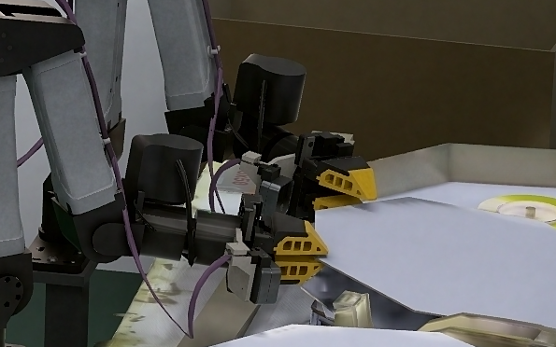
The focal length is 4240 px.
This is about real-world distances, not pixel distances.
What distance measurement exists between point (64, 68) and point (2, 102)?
0.071 m

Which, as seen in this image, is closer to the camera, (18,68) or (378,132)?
(18,68)

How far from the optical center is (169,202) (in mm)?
4398

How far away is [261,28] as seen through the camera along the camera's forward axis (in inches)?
245.26

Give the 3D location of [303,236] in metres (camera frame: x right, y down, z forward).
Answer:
(0.026, 0.066, 4.414)

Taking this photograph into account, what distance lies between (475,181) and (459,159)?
1.29 inches

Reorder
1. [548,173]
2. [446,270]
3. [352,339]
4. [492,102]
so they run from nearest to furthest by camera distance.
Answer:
[352,339] → [446,270] → [548,173] → [492,102]

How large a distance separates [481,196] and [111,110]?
0.526 m

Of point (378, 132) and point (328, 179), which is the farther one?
point (378, 132)

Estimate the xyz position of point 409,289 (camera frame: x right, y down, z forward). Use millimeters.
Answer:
(137, 121, 4395)

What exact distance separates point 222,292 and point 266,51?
166.9 centimetres

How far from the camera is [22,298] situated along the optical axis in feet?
14.270

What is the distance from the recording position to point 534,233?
464.0 centimetres

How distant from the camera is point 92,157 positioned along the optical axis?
4.339 m

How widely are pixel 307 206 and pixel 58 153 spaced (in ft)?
1.334

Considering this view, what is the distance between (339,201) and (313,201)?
0.029 metres

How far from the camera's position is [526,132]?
20.310 ft

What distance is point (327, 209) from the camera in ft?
15.047

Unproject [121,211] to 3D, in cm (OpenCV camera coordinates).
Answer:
(-16.2, 3.9, 436.3)

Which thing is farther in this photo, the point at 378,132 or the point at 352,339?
the point at 378,132

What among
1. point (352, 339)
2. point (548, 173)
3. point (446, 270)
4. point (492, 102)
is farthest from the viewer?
point (492, 102)

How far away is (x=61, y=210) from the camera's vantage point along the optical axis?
4.379 m

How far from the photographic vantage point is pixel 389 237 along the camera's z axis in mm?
4537
